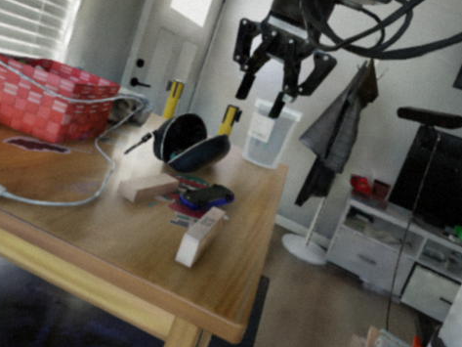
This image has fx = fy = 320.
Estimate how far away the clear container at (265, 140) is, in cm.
72.6
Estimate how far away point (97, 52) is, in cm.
189.7
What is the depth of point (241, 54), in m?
0.434
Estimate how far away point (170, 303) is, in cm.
22.6
